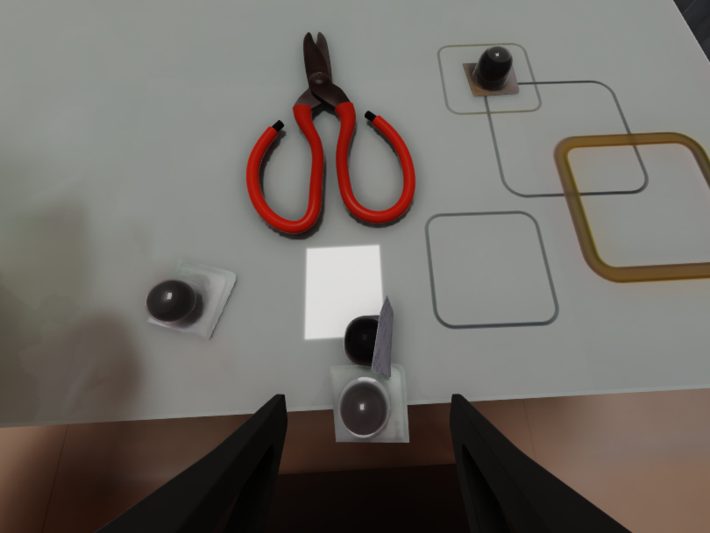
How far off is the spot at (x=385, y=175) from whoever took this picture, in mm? 198mm
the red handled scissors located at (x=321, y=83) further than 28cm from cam no
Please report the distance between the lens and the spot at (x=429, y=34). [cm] 23.4cm
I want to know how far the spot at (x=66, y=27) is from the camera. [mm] 256mm
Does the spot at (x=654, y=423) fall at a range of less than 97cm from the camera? yes
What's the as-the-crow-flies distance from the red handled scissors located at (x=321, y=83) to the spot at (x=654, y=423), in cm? 73.6cm
